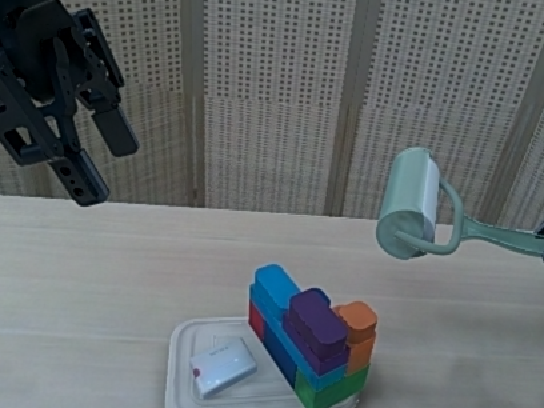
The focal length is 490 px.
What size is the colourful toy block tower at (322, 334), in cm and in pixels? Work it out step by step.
True span ≈ 14.5 cm
Edges: (275, 264), (360, 390)
Span in the image = sqrt((360 - 275)^2 + (390 - 264)^2) = 152 px
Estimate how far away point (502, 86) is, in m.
1.346
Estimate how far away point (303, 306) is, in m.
0.426
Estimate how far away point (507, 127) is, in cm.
140.2
